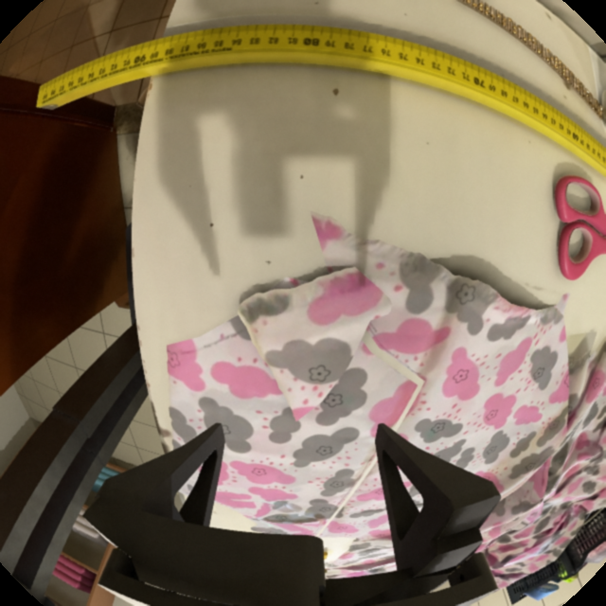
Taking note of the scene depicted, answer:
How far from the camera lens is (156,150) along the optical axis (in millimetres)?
135

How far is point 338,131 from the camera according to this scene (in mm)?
134

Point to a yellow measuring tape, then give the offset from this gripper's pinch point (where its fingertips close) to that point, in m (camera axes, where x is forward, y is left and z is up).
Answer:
[221,50], offset (-0.035, 0.042, 0.205)

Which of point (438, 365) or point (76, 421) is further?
point (76, 421)

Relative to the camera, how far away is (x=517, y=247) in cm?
15.9

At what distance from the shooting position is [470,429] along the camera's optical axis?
22.8 cm

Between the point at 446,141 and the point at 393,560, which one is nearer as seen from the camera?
the point at 446,141

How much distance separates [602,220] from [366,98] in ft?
0.77

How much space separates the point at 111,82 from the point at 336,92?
14.8cm

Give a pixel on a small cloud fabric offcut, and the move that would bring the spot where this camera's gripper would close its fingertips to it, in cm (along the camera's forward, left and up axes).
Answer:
[334,303], offset (3.5, -2.1, 6.9)

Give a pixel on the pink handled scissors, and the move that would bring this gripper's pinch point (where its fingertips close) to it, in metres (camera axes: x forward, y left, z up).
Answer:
[579,267], offset (0.016, -0.238, 0.100)

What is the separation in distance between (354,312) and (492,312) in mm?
103

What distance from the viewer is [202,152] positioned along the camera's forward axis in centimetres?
13.8

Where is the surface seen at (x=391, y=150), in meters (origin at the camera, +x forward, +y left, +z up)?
(0.138, -0.052, 0.089)

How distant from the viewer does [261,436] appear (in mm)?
221

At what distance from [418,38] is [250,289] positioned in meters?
0.20

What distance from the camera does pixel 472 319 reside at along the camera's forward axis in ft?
0.55

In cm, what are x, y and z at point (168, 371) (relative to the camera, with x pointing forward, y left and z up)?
(19.7, 10.8, -5.5)

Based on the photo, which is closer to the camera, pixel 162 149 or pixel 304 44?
pixel 304 44

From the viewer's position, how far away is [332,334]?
0.18 meters
